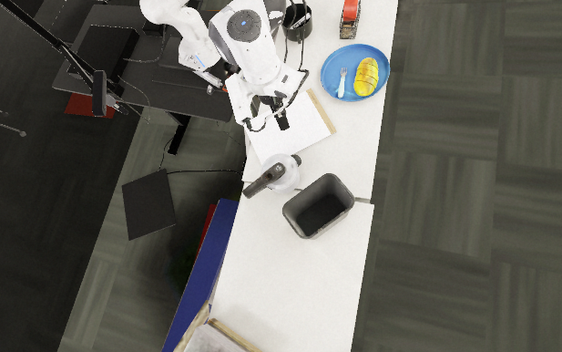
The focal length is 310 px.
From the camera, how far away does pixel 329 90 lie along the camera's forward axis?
3.893ft

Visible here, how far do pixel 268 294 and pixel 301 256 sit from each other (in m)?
0.164

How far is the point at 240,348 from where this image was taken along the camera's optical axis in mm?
905

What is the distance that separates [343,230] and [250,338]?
46.2 cm

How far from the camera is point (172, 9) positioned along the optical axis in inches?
44.47

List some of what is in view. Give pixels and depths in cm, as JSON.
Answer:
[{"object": "black trash bin", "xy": [323, 201], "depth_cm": 105.8}, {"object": "red tape roll", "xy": [349, 12], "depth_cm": 118.4}, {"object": "yellow toy bread", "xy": [369, 79], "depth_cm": 112.6}, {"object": "saucepan lid", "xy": [277, 165], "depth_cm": 102.0}, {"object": "blue plate", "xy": [332, 78], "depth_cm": 120.0}]

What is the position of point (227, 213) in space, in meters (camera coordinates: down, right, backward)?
(0.145, -0.205, -1.154)

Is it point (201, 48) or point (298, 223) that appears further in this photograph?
point (201, 48)

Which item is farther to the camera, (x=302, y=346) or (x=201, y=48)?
(x=201, y=48)

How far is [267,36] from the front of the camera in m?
0.606

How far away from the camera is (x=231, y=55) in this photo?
65.9 centimetres

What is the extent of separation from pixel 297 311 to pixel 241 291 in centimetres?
19.6

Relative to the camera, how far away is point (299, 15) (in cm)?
129.3

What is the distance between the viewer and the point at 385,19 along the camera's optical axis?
48.77 inches

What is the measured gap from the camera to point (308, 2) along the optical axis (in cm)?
134.6

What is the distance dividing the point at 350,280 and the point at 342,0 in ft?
3.635

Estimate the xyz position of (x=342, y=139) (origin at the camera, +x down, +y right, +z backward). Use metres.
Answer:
(-0.128, 0.221, -1.118)

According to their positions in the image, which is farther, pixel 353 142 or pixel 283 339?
pixel 353 142
